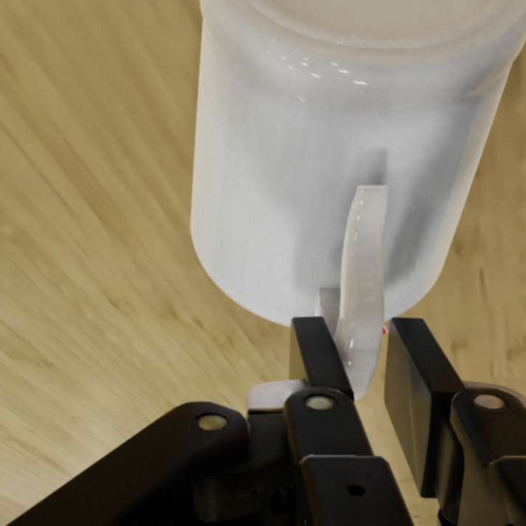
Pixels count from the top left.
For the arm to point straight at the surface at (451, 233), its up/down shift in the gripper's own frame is twenty-three millimetres up.
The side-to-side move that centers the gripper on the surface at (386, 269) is eight millimetres right.
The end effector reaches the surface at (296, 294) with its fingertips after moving twelve millimetres left, nine millimetres up and seventeen millimetres forward.
